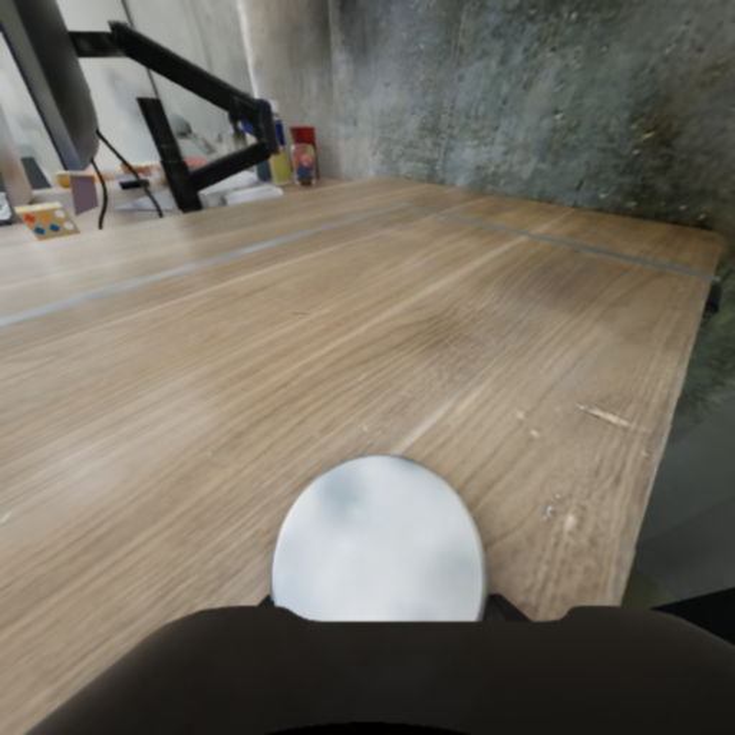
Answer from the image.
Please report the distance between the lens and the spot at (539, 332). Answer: 255 millimetres
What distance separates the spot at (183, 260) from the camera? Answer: 375 millimetres
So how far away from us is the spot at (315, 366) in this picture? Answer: 222 millimetres
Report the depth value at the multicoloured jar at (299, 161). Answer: 858 millimetres
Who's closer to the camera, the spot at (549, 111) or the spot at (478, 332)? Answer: the spot at (478, 332)
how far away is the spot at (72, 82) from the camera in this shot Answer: 451 millimetres
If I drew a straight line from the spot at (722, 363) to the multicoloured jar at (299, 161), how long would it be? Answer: 1105 millimetres
